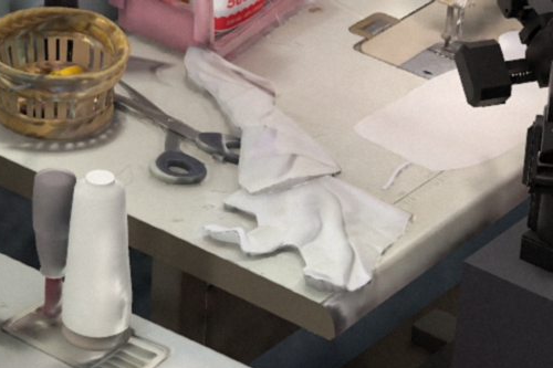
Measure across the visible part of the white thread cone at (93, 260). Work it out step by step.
Physical span ≈ 5.8 cm
Opposite edges: (66, 260), (129, 260)
Span in the image = 129 - 66 = 63 px
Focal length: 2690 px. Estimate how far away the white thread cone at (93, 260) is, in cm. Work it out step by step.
Depth = focal length × physical span / span in the image = 2690 × 5.8 / 63 = 247.7 cm
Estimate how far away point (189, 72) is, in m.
2.854
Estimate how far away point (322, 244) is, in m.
2.584
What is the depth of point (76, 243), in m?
2.436
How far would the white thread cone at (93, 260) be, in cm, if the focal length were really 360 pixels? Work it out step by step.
Depth = focal length × physical span / span in the image = 360 × 5.8 / 63 = 33.1 cm
